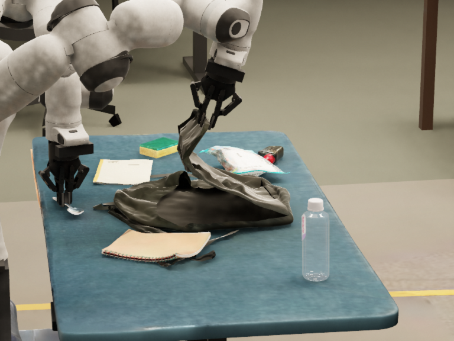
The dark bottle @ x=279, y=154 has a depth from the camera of 4.6 m.
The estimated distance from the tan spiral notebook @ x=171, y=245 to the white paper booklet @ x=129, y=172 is 0.6 m.
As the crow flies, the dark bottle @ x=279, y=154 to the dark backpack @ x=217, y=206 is 0.4 m.
